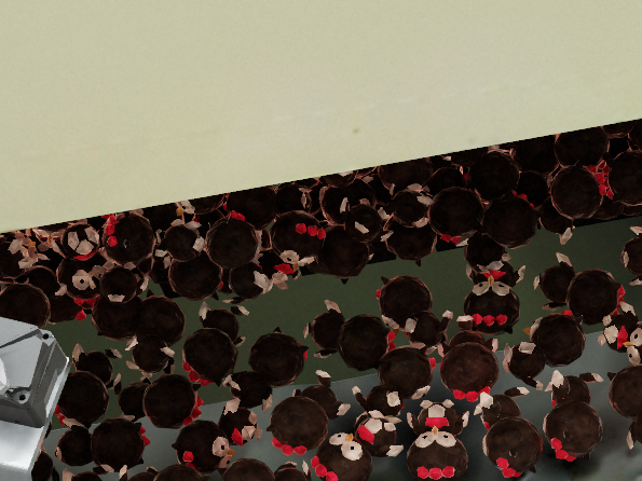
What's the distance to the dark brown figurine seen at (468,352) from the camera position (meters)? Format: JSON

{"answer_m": 1.125}

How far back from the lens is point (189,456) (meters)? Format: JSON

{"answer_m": 1.115}

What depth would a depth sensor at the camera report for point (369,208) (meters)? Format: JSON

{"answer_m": 1.166}

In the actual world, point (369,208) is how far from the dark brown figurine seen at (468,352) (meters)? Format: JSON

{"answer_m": 0.082}

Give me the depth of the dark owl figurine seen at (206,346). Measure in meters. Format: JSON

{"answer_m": 1.150}

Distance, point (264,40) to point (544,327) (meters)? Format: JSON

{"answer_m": 0.271}

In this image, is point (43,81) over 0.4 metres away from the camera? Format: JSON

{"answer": true}

